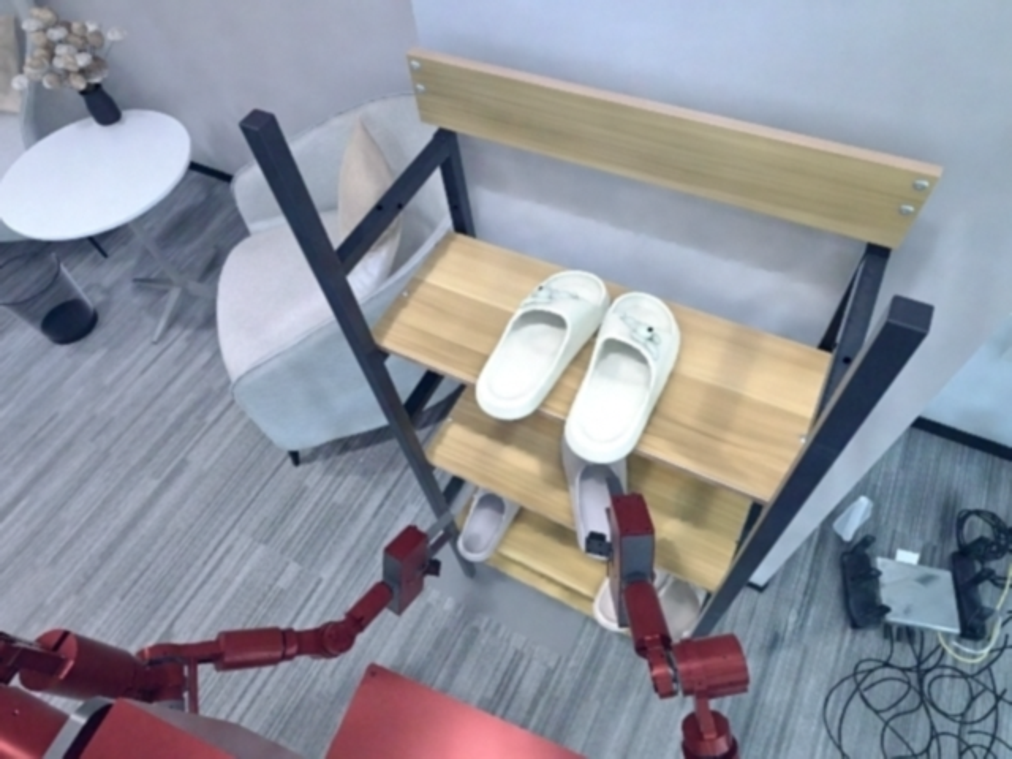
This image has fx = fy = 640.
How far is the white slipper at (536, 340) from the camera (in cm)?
85.6
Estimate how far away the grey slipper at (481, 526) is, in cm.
148.8
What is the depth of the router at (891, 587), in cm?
153.2
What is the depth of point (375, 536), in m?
1.860
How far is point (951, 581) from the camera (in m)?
1.624
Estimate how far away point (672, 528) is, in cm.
110.3
